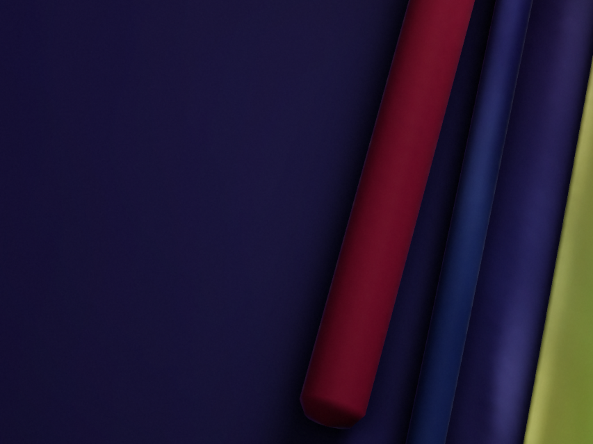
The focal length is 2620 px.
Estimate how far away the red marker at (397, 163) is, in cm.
56.4
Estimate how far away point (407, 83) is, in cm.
55.8
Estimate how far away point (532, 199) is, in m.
0.56
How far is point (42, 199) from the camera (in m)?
0.56
